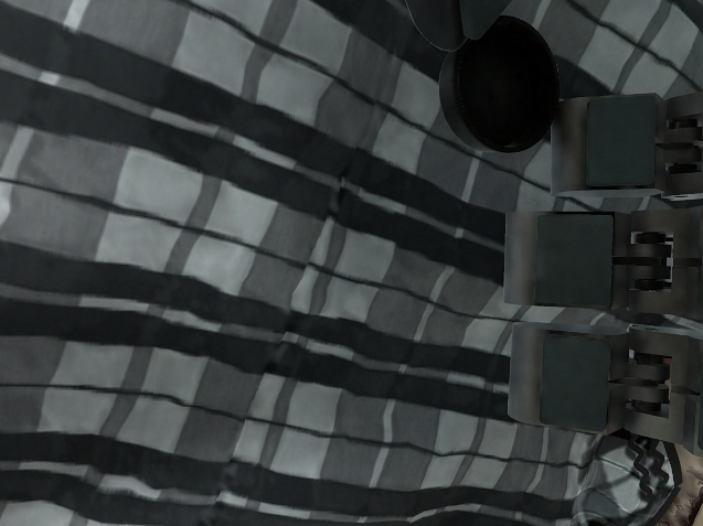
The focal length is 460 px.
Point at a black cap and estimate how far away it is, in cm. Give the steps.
Pixel: (514, 99)
Edges: (450, 127), (552, 54)
Size in the image = √((552 − 450)² + (127 − 54)²) = 125 px
True size ≈ 3.3 cm
Distance = focal length × true size ÷ size in the image = 460 × 3.3 ÷ 125 = 12.1 cm
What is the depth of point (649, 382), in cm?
11.6
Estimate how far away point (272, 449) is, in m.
0.165
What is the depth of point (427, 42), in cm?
15.4
